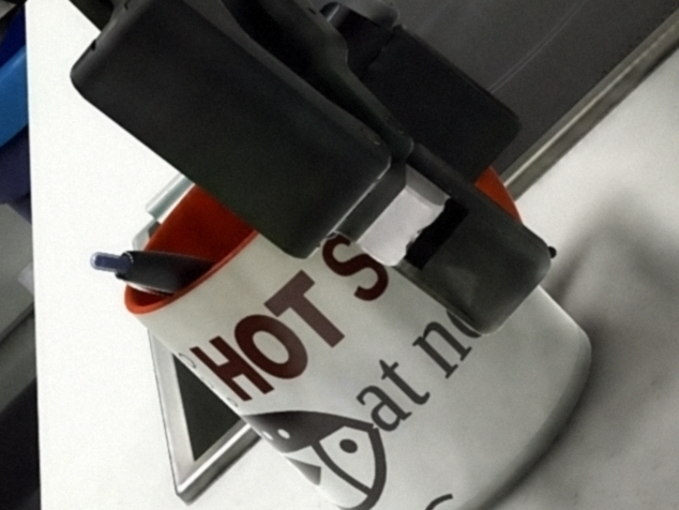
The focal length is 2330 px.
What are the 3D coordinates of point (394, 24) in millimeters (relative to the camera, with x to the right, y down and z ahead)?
(13, -55, 560)

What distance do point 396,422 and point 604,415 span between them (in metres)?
0.05

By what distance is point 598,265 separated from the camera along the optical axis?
0.67m

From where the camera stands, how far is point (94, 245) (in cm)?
112.3

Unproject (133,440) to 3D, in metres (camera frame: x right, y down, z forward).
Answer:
(-0.076, 0.069, 0.862)

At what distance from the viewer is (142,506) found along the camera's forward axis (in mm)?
802

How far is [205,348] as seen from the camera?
23.47 inches

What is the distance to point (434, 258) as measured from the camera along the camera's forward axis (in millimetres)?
477

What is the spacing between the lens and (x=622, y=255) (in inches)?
26.03

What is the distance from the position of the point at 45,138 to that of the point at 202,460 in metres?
0.67

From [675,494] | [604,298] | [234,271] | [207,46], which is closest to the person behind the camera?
[207,46]

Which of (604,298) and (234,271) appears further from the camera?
(604,298)

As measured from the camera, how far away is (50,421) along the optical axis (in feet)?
3.15

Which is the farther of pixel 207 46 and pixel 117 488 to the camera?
pixel 117 488

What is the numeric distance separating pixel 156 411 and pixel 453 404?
0.942 ft

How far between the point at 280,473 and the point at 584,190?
0.424 ft

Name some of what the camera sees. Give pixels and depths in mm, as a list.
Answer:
- pen (146, 275): 579 mm

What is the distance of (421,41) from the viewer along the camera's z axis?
1.797 ft
